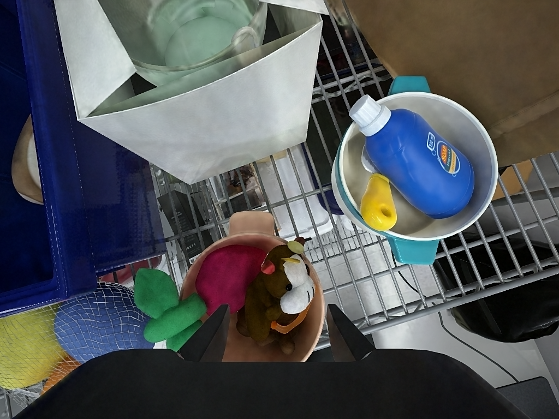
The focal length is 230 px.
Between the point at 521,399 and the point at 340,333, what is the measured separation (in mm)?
1318

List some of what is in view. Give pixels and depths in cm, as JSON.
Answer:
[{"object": "white cardboard box", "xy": [140, 113], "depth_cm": 12.5}, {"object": "blue bottle", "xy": [404, 143], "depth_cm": 17.3}, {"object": "brown doll", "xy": [284, 282], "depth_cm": 16.2}, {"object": "yellow toy", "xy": [374, 210], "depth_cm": 16.7}]

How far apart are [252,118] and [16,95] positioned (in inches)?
10.30

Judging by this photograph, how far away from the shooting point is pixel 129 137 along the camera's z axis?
14.5cm

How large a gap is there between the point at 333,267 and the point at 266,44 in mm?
919

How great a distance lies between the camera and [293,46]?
0.410ft

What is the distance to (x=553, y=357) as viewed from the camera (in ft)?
2.736

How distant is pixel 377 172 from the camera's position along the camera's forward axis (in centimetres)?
20.6

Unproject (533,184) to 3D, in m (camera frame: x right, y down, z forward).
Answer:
(0.758, -0.076, 0.695)

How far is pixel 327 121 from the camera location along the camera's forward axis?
2.090 feet

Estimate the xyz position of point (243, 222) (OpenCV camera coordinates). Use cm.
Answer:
(-3.0, 1.1, 19.8)

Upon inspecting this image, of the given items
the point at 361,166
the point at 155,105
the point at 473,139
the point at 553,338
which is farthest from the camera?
the point at 553,338

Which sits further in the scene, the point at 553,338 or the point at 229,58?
the point at 553,338

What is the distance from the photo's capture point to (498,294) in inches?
27.11

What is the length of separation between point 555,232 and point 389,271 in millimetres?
825

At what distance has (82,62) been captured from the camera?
12.1 cm

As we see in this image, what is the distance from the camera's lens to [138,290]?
6.41 inches

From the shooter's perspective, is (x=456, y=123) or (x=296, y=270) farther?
(x=456, y=123)
